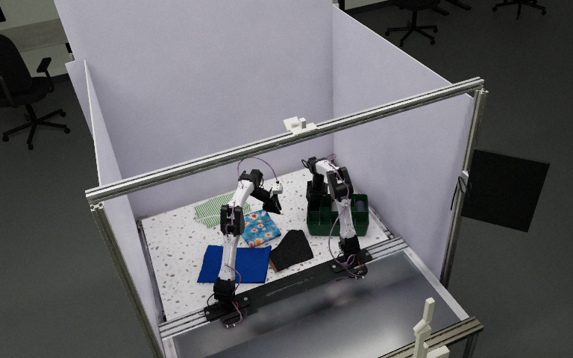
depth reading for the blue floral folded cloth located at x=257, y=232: 2.52 m
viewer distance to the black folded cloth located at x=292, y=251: 2.42 m
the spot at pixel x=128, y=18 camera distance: 2.11 m
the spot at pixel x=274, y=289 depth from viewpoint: 2.25 m
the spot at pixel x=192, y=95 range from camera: 2.42 m
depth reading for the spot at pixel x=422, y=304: 2.13 m
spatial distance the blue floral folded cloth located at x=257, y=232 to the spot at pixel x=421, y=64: 1.15 m
